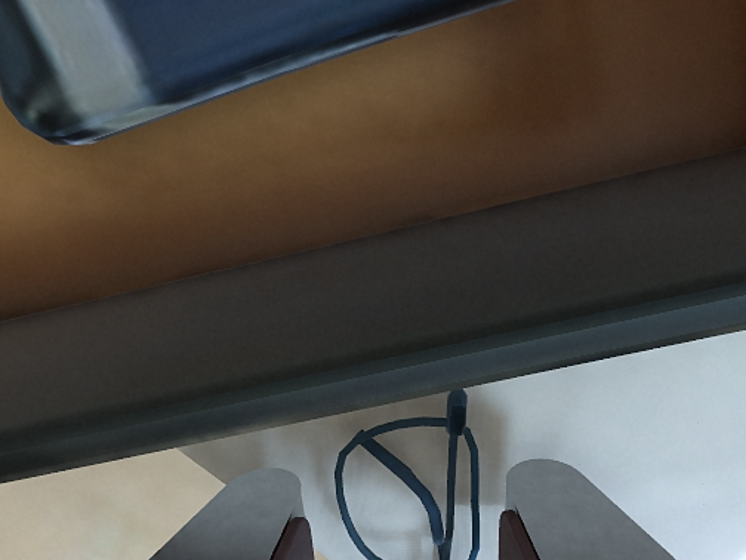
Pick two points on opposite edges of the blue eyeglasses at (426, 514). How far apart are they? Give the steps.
Physical span ~ 4.0 cm
Edges: (340, 514), (479, 514)
Apparent span = 479 - 340 = 139 px
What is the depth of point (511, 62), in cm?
12.8
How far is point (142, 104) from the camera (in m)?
0.116
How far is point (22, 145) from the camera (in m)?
0.135
